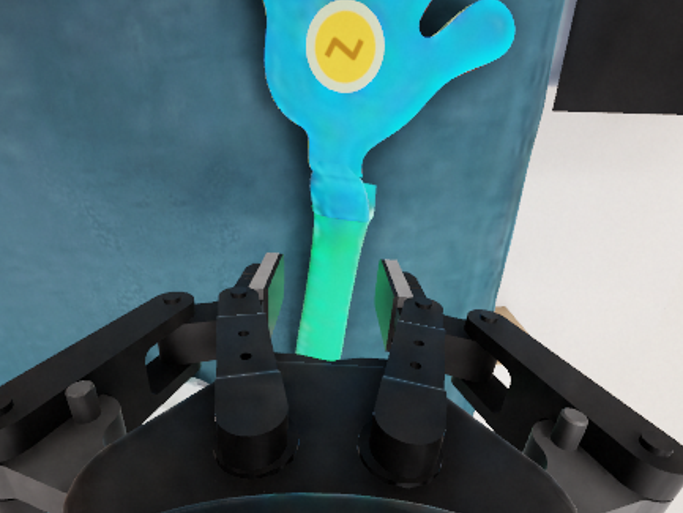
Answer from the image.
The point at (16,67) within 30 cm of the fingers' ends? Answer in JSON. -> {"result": true}
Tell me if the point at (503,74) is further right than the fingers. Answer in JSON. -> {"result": true}
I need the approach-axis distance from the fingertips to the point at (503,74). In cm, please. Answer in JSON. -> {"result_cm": 7.1}
